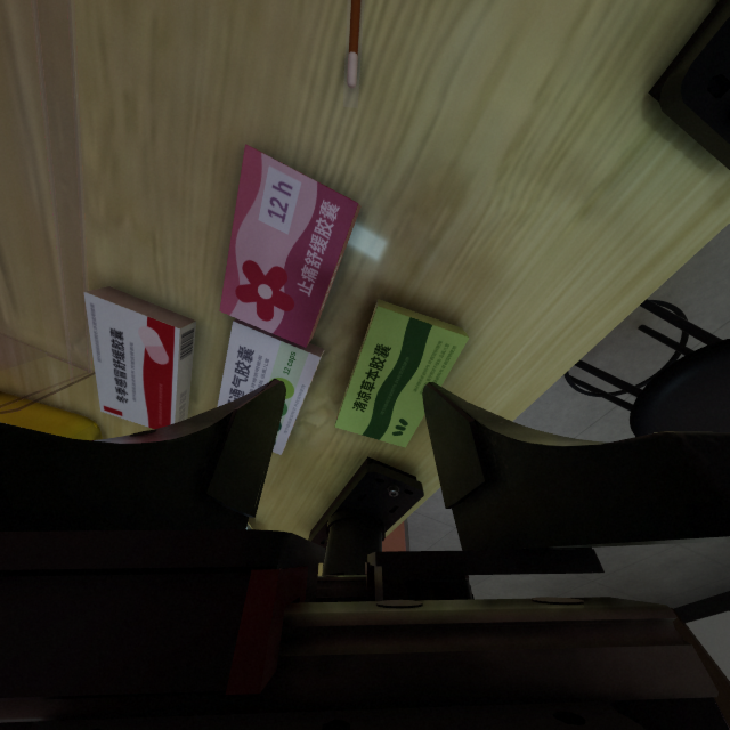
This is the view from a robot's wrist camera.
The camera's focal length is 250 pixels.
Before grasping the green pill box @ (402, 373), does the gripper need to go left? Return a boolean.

False

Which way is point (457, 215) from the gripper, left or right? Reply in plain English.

It's right for point (457, 215).

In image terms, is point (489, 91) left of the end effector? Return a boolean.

False

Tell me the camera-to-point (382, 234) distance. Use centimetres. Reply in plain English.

Estimated at 17.0 cm.

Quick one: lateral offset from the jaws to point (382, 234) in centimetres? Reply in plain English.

Close to 2.0 cm to the right.

